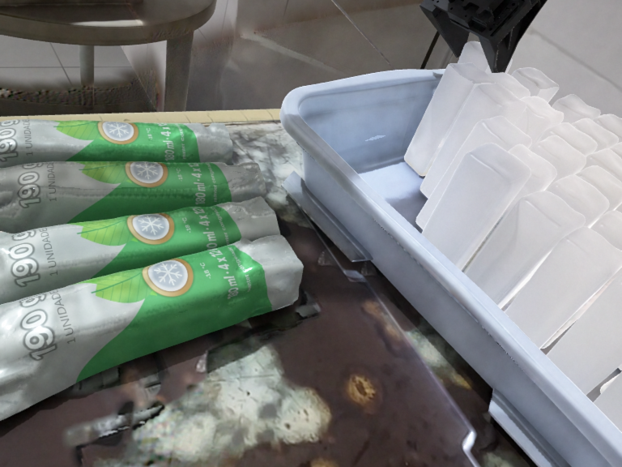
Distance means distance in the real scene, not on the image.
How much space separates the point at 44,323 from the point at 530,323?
338 millimetres

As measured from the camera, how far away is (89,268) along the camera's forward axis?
1.148ft

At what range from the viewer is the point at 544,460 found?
0.373 metres

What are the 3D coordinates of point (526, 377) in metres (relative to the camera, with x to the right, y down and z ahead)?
(0.148, 0.099, 0.373)

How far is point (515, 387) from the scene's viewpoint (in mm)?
388

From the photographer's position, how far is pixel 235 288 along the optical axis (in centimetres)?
37.2

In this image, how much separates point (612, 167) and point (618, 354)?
18.4 centimetres

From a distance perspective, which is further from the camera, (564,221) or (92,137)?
(92,137)

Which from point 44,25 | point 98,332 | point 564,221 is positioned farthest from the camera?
point 44,25

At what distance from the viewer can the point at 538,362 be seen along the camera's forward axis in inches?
13.15

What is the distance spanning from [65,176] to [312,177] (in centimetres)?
20.7

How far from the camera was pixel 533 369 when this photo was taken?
0.336 m

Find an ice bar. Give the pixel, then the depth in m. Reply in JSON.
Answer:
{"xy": [587, 255], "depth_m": 0.373}

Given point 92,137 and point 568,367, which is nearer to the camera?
point 568,367

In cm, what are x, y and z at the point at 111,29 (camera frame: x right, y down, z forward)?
(-39.9, -40.7, 108.6)

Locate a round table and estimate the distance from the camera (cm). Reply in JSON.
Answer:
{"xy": [82, 28], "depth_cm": 105.6}

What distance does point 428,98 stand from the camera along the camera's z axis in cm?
62.9

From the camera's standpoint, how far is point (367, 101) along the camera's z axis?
0.561 metres

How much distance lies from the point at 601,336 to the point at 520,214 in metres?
0.099
